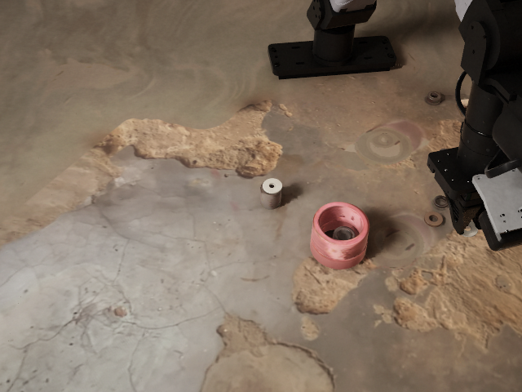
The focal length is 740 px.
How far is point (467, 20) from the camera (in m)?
0.694
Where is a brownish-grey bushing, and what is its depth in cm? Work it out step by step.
Position in the image: (273, 202)
Endpoints: (260, 196), (281, 196)
Size in the image = 281 − 260 = 21 px
Real size ≈ 2.8 cm
Distance = focal length × real size ÷ size in the image = 740 × 2.8 ÷ 21 = 98.7 cm
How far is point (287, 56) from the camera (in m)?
1.168
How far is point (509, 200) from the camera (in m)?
0.738
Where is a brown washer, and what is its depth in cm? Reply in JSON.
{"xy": [430, 213], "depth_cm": 97.8}
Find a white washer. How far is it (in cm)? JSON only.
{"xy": [279, 186], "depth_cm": 96.6}
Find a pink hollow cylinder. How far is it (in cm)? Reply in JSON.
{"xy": [322, 259], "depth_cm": 91.7}
